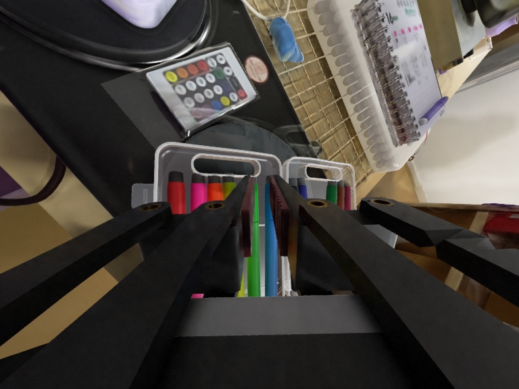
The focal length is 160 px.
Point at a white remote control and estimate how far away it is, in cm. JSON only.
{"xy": [192, 100], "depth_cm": 13.4}
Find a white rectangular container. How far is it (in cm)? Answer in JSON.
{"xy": [348, 78], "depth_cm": 24.6}
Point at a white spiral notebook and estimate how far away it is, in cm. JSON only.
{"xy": [388, 33], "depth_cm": 21.7}
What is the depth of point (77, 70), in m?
0.110
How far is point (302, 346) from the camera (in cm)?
1.8
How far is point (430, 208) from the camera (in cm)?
131.6
